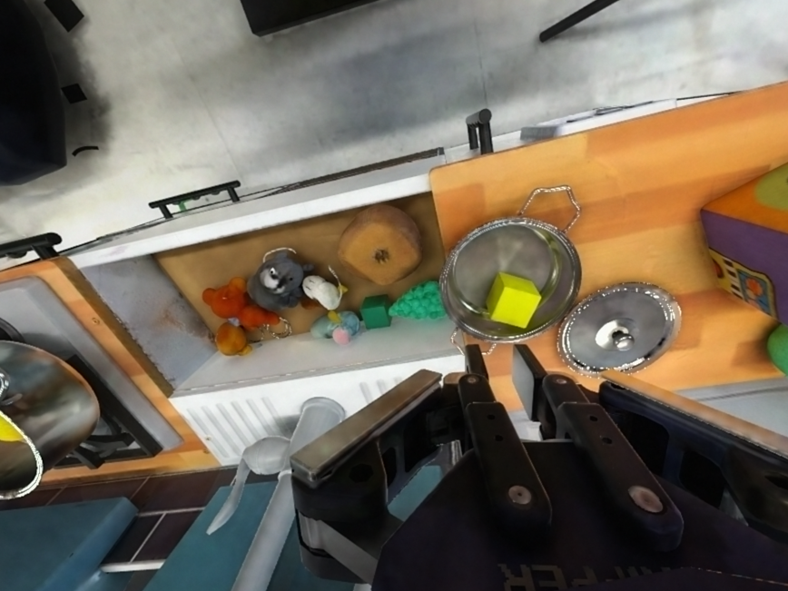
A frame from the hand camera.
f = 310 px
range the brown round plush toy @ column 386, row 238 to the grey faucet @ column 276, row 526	23.9cm.
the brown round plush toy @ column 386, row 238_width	7.8cm.
